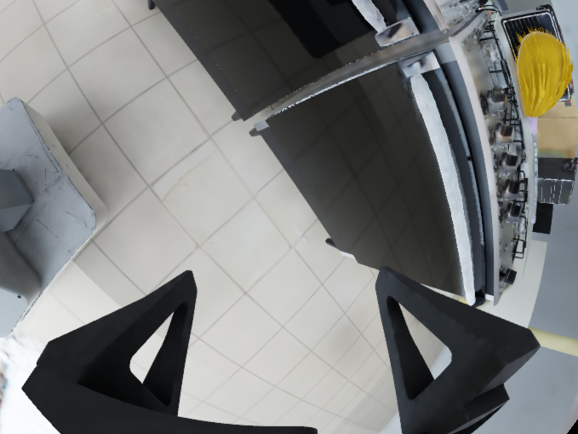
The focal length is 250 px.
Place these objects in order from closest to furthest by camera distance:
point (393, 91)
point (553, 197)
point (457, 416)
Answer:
point (457, 416) < point (393, 91) < point (553, 197)

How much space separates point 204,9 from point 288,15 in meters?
0.295

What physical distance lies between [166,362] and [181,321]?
0.020 meters

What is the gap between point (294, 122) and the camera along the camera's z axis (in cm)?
66.0

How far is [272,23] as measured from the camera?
1.324ft

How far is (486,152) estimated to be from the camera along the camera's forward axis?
0.311 m

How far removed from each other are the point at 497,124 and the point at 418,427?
0.447 metres

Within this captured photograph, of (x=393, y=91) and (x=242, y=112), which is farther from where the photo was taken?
(x=242, y=112)

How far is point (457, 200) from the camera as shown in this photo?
38.3cm

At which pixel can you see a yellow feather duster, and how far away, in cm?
[535,96], 28.3 cm

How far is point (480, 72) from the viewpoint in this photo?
0.897 ft

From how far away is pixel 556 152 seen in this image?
17.14 inches

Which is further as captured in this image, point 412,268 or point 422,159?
point 412,268

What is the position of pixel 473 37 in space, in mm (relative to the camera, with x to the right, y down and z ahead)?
(320, -301, 265)

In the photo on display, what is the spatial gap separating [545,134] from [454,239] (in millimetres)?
446

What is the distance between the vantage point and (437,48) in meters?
0.273

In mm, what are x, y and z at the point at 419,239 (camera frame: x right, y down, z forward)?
(361, 63, 627)

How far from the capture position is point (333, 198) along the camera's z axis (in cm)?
81.3
